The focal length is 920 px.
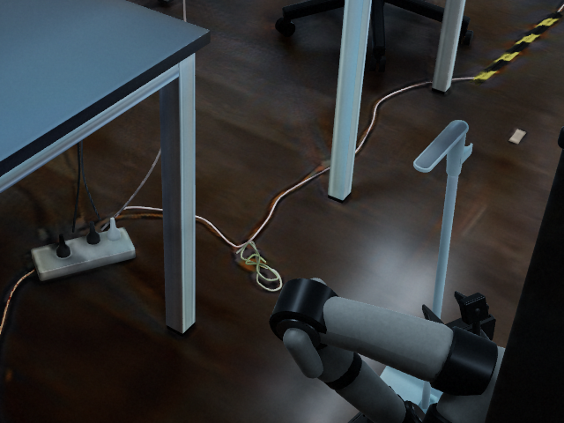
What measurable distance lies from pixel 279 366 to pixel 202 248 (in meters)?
0.45

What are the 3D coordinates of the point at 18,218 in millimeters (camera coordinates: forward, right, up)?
(2470, -709, -18)

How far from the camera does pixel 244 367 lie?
2.09 meters

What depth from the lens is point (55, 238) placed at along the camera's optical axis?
2411mm

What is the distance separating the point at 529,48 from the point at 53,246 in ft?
6.31

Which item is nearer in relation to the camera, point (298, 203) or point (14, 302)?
point (14, 302)

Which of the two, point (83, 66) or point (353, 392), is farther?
point (83, 66)

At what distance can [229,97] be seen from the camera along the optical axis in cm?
299.7

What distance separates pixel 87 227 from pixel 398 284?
838 millimetres

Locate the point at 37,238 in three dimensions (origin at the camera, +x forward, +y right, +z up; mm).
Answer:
(2408, -643, -71)

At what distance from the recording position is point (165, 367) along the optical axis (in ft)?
6.82

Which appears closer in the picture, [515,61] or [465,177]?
[465,177]

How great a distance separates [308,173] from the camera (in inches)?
105.78

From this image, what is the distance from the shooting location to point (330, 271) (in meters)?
2.35

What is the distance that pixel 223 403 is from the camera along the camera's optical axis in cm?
200.6

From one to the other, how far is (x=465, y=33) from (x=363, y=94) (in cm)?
54.0

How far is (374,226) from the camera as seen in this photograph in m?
2.51
